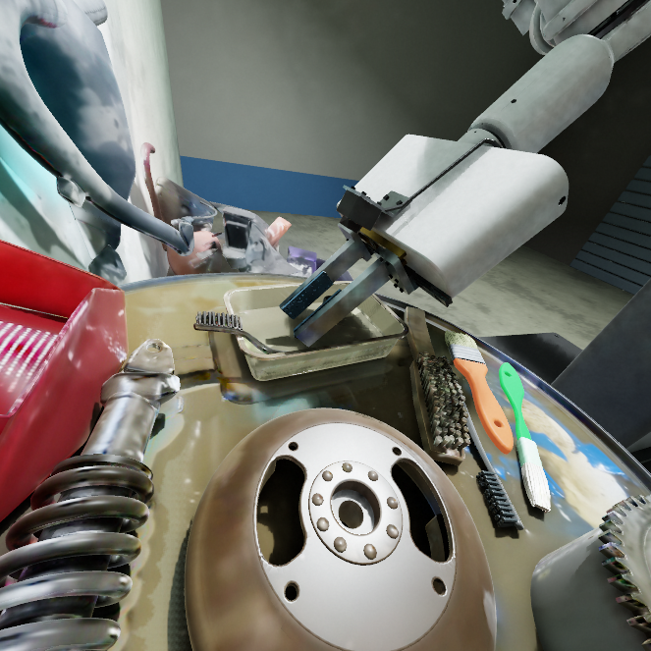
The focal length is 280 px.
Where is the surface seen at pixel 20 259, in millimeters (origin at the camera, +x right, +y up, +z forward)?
(-215, 45, 193)

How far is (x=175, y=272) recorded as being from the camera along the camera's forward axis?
102.4cm

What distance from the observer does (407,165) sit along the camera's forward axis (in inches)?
9.72

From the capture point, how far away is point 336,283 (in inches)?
13.91

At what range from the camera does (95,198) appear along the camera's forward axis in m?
0.414

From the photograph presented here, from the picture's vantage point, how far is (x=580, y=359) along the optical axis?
0.507 metres

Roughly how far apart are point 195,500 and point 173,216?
109.9cm

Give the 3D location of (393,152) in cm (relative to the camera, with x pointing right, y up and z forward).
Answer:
(6.1, 15.6, 27.0)

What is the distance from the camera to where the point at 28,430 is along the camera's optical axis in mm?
129

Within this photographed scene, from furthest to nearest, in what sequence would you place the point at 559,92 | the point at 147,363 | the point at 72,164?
the point at 72,164
the point at 559,92
the point at 147,363

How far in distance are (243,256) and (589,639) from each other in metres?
0.825

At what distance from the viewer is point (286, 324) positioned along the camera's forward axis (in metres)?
0.302

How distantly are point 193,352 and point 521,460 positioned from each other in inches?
11.74

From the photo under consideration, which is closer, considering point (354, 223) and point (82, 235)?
point (354, 223)

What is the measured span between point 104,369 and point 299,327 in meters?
0.145

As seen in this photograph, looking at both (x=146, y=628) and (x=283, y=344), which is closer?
(x=146, y=628)

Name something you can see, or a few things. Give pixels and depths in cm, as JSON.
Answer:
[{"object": "small gray brush", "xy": [502, 509], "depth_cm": 17.8}, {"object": "orange paint brush", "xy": [462, 354], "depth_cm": 32.0}, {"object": "brown drum", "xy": [396, 600], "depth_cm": 10.8}, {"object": "wooden handled wire brush", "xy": [444, 437], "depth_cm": 20.1}, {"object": "small dark brush", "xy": [223, 324], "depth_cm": 22.6}]

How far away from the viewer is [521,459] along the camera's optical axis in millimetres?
220
